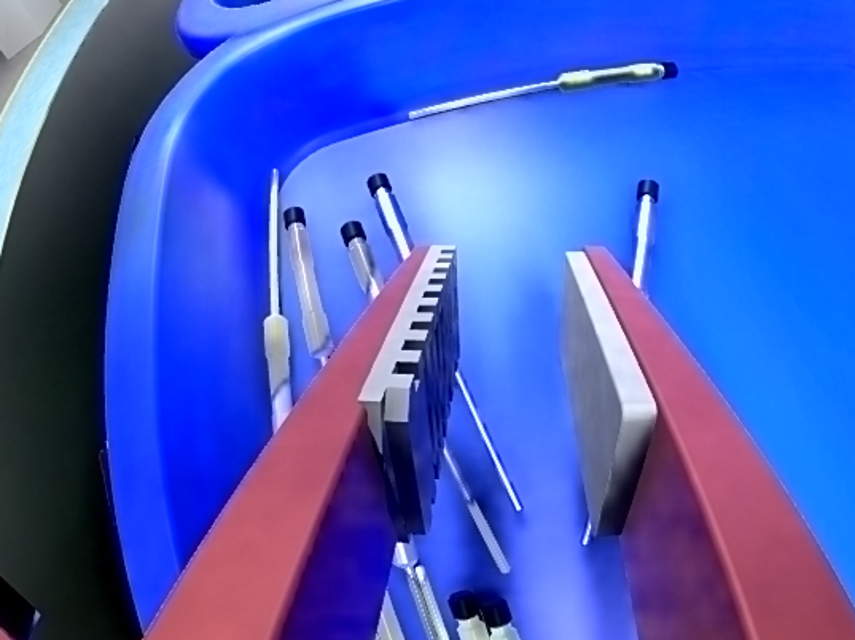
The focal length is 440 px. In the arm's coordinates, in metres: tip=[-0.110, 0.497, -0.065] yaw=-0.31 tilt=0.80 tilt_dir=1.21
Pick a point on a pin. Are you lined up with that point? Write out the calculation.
Pin: at (640, 218)
Spot straight below the gripper: (502, 344)
Error right in the picture ≈ 0.034 m
Error up in the picture ≈ 0.030 m
Picture right, in the arm's axes = (cos(yaw), sin(yaw)) = (cos(-0.31), sin(-0.31)) = (0.952, -0.305)
Picture up, in the arm's axes = (-sin(yaw), cos(yaw)) = (0.305, 0.952)
Move = error right · picture right + error up · picture up = 0.034 · (0.952, -0.305) + 0.030 · (0.305, 0.952) = (0.042, 0.018) m
Goal = tip + move = (-0.110, 0.497) + (0.042, 0.018) = (-0.068, 0.515) m
Length of the move = √(0.042² + 0.018²) = 0.046 m
Lined up (within 0.02 m)? 0.046 ≥ 0.02, so no
